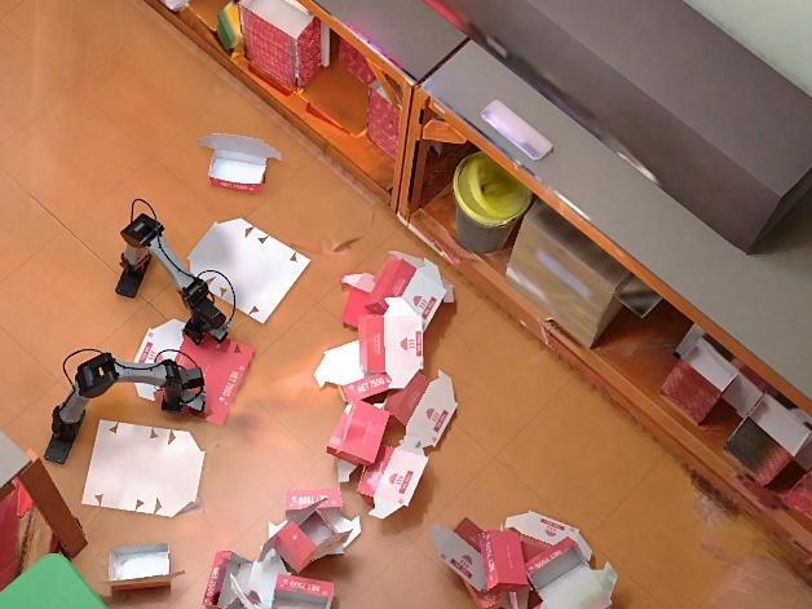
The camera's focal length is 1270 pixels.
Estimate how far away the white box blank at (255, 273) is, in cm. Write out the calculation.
Actual span ≈ 34.7 cm
Opposite edges: (201, 240), (286, 292)
Span in pixels = √((286 − 201)² + (292 − 240)²) = 100 px
Depth = focal length × actual span / span in pixels = 1270 × 34.7 / 100 = 440.7 cm
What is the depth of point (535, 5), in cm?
337.2
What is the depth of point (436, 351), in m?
4.259
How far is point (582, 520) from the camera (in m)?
4.096
